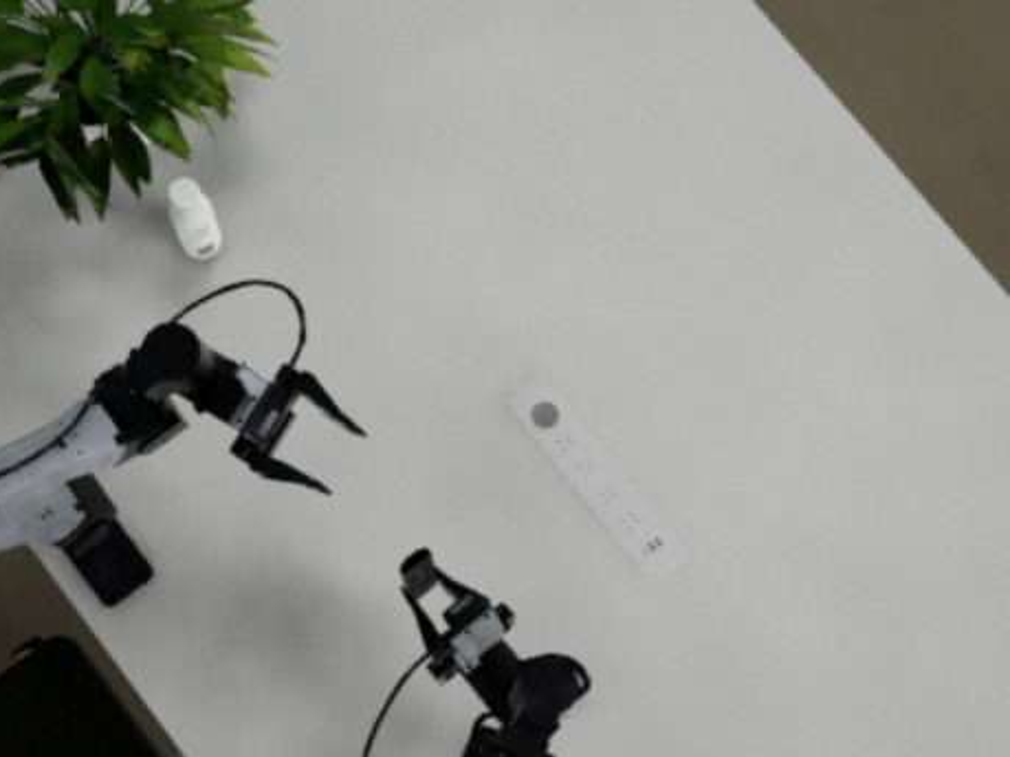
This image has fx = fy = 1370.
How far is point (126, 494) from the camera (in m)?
1.644
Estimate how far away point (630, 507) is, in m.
1.669
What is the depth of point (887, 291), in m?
1.746
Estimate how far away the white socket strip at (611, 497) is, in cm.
166.6
